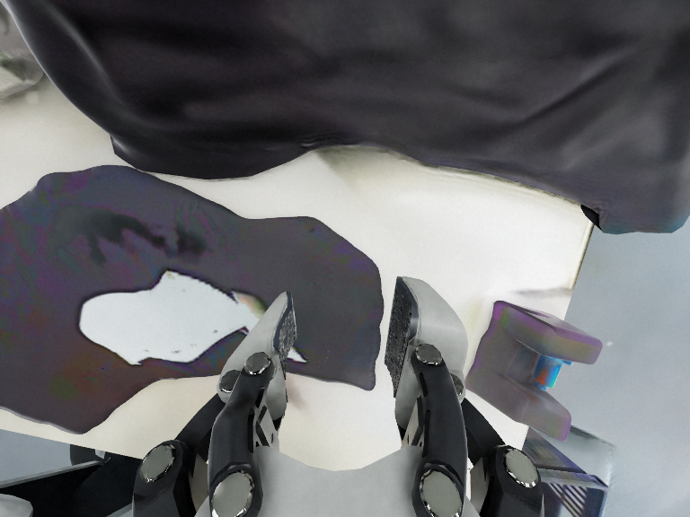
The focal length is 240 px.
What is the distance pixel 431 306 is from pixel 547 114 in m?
0.21

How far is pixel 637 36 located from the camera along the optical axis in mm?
145

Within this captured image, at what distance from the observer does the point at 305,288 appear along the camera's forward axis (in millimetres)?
284

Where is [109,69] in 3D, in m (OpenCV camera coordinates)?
(-0.147, -0.118, 0.147)

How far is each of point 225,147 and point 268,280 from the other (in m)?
0.15

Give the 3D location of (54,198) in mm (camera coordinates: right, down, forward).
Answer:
(-336, -69, 273)

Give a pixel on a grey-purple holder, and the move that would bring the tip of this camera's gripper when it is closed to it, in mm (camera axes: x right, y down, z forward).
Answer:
[533, 343], offset (194, 66, 110)

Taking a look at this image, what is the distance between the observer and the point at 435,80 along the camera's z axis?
0.17 m

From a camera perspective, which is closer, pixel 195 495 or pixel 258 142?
pixel 195 495

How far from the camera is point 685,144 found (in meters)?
0.23

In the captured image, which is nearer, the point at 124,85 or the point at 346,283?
the point at 124,85

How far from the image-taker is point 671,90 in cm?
19.3

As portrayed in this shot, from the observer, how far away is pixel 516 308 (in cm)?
26.9

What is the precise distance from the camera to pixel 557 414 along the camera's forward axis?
0.23m

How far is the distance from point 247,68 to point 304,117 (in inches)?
2.36

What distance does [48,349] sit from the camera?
0.28 metres

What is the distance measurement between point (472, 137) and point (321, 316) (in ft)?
0.79

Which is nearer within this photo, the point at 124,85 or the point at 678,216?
the point at 124,85
